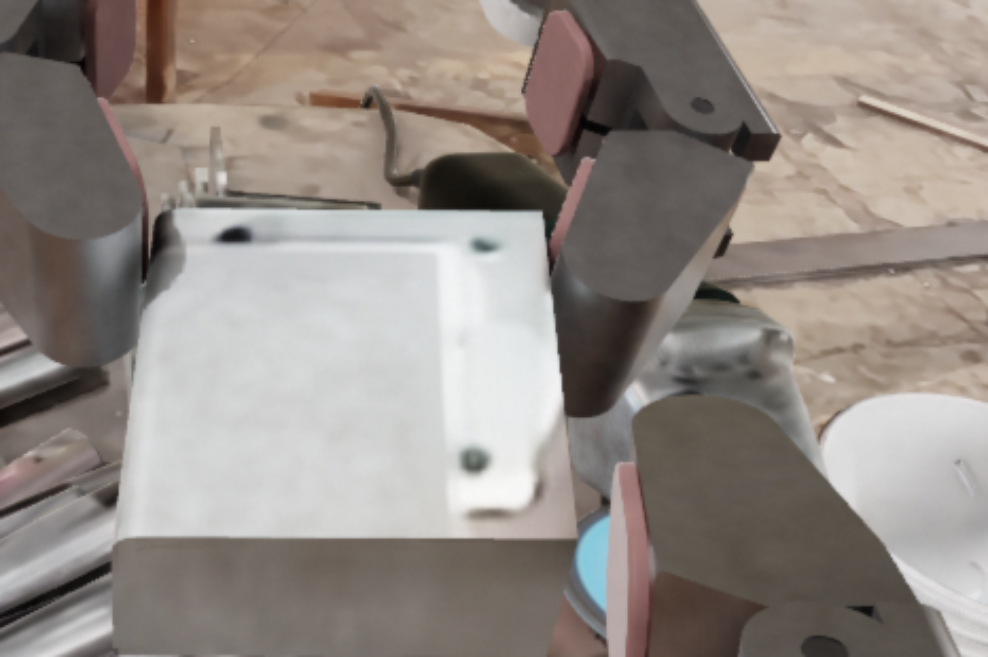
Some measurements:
<question>From this photo, how wide is the steel angle bracket at 316,473? Answer in a sentence.</question>
<answer>The width of the steel angle bracket at 316,473 is 71 millimetres.</answer>
<question>Camera-to-steel angle bracket at 316,473 range? Answer in a sentence.</question>
<answer>The depth of the steel angle bracket at 316,473 is 208 millimetres.</answer>
